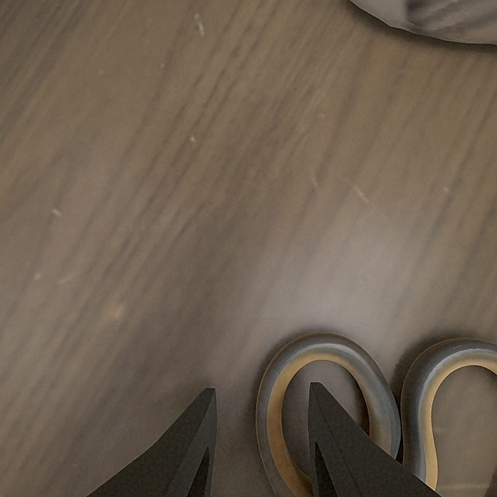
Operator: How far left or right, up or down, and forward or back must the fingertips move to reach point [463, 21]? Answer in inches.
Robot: right: 2.3 / up: 4.0 / forward: 1.9
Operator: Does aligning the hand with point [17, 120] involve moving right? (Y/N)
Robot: N
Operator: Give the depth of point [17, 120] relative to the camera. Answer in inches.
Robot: 5.3
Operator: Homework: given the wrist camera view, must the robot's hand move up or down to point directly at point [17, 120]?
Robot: up
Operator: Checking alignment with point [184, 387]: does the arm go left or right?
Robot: left
